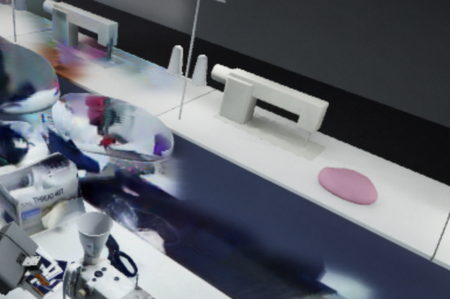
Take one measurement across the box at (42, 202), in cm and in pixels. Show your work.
Real size ≈ 19.8 cm
Endpoints: (27, 164), (52, 227)
Size in the image = √((52 - 27)² + (227 - 164)²) = 68 px
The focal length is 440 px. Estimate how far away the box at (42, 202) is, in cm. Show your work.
Distance from the camera = focal length · real size / size in the image = 440 · 19.8 / 68 = 128.1 cm
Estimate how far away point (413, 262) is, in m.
1.370
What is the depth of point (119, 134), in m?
1.617
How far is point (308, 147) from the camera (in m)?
1.882
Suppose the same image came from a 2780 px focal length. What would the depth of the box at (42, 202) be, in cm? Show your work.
Distance from the camera = focal length · real size / size in the image = 2780 · 19.8 / 68 = 809.5 cm
